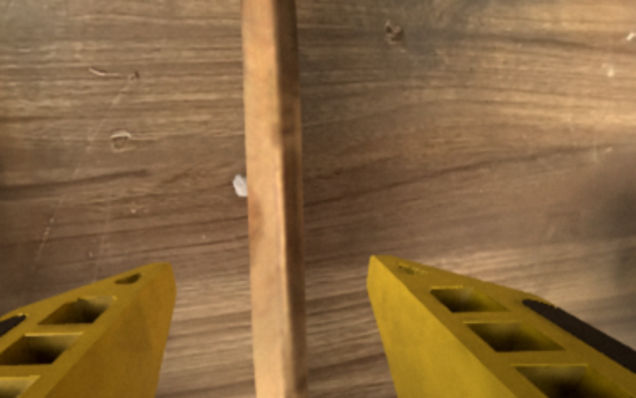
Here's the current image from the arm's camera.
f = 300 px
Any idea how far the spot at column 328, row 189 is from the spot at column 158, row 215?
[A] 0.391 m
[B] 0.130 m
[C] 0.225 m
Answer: B
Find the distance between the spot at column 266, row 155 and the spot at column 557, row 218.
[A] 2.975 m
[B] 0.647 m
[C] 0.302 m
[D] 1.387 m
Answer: C
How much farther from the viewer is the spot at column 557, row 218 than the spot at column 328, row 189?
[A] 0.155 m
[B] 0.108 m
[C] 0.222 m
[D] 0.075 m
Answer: D
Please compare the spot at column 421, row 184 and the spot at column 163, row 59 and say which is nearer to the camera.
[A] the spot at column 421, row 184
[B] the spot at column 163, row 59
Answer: B
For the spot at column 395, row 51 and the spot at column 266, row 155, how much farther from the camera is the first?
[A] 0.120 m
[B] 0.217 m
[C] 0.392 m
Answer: A
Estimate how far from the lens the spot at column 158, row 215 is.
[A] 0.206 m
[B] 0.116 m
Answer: A
